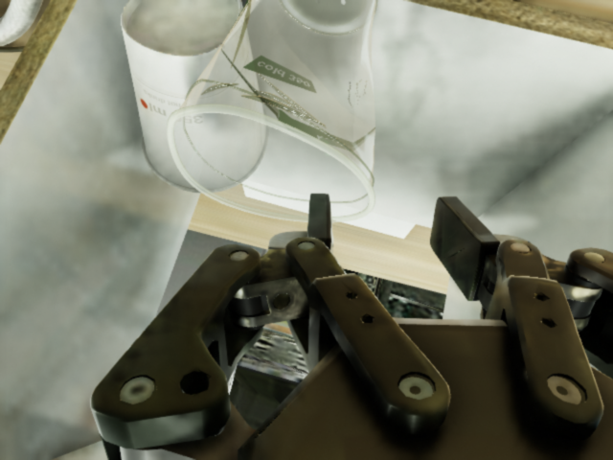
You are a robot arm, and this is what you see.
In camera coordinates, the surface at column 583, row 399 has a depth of 0.074 m.
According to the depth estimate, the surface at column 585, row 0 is 0.215 m from the camera.
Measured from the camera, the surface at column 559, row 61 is 0.233 m away.
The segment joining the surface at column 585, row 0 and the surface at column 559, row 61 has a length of 0.029 m.
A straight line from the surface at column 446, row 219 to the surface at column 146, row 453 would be 0.119 m long.
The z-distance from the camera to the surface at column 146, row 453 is 0.077 m.
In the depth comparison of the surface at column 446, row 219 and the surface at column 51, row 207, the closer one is the surface at column 446, row 219.
